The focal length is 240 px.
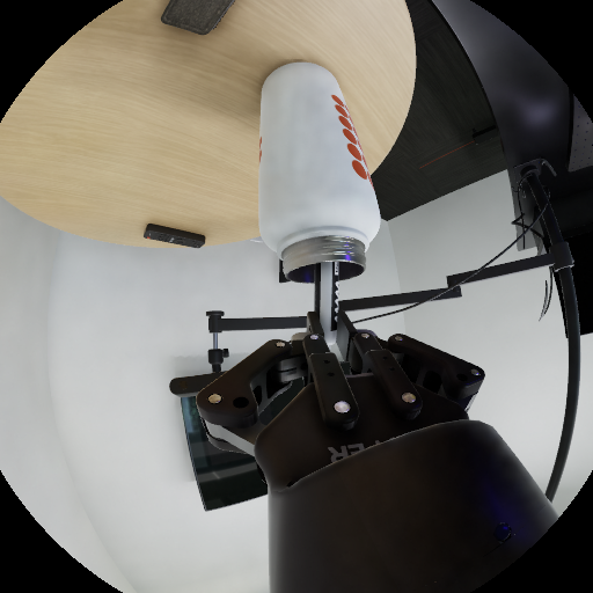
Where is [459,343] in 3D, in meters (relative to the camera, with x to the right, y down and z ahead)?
(1.166, 0.336, 1.397)

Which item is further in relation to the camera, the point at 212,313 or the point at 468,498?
the point at 212,313

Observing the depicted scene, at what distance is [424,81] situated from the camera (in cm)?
60.0

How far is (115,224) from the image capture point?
426 mm

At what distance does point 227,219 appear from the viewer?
1.657 feet

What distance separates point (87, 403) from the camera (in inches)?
22.33

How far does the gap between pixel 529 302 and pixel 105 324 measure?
7.251 feet

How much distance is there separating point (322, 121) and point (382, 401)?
18.0 cm

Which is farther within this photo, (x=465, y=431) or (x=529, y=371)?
(x=529, y=371)

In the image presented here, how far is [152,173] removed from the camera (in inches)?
12.09

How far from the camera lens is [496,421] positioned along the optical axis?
1.056 m

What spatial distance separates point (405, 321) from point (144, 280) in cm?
181.4

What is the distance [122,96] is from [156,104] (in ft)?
0.162

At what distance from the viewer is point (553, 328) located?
0.826m

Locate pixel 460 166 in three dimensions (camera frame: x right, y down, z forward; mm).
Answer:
(1075, -854, 1126)

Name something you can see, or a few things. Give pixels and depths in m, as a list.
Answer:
- white bottle [323,193]: 0.127 m
- black remote control [154,232]: 0.463 m

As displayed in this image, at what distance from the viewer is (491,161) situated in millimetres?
1004
